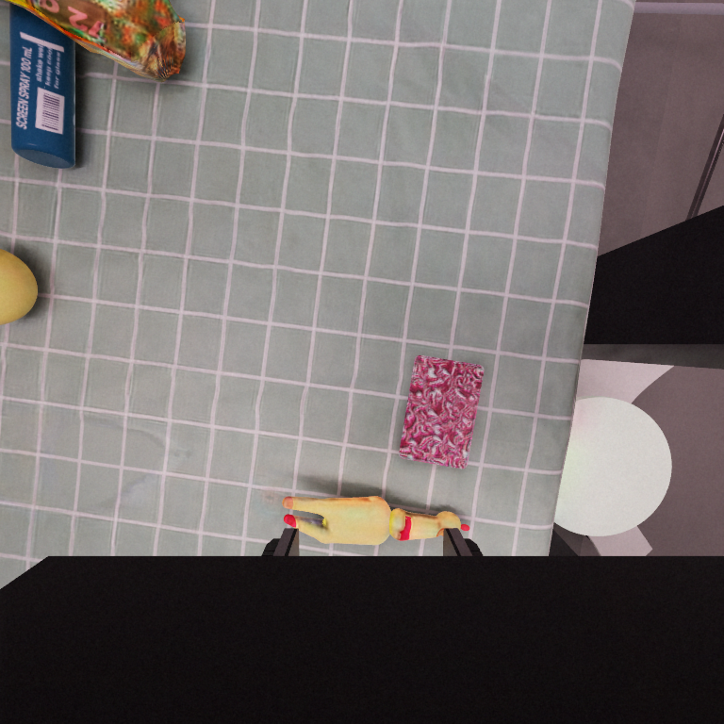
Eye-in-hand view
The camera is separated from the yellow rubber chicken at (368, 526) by 29.5 centimetres.
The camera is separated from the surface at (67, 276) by 32.5 centimetres.
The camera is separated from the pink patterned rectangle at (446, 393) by 31.1 centimetres.
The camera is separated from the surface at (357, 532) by 29.4 centimetres.
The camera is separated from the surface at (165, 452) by 33.0 centimetres.
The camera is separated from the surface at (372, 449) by 32.1 centimetres.
